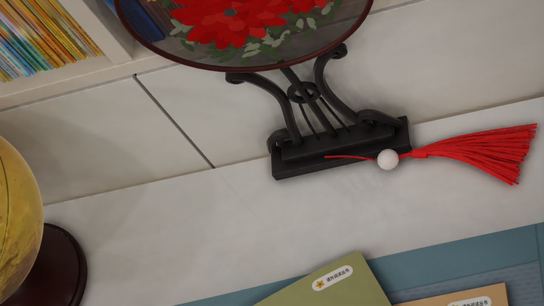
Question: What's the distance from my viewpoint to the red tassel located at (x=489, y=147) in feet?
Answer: 4 feet

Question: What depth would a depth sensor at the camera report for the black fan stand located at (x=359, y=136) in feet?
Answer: 4 feet

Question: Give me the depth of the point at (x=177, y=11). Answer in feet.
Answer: 4 feet

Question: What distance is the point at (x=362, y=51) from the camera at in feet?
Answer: 4 feet

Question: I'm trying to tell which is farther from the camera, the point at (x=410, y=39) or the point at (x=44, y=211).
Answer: the point at (x=44, y=211)

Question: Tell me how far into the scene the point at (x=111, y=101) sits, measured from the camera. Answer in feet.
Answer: 4 feet

